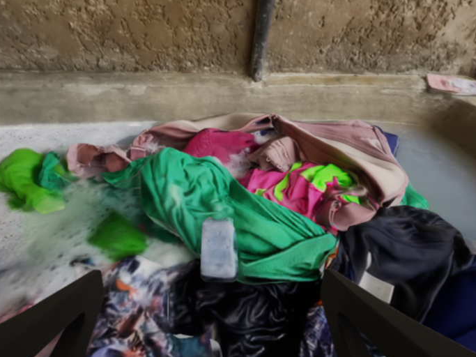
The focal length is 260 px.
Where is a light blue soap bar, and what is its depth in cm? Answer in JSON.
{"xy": [219, 236], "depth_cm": 24.8}
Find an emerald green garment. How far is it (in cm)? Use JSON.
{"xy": [289, 240], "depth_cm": 25.3}
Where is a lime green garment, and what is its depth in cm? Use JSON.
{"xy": [34, 192], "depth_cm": 34.2}
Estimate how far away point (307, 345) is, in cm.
21.7
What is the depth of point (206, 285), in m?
0.26
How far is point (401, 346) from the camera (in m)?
0.06
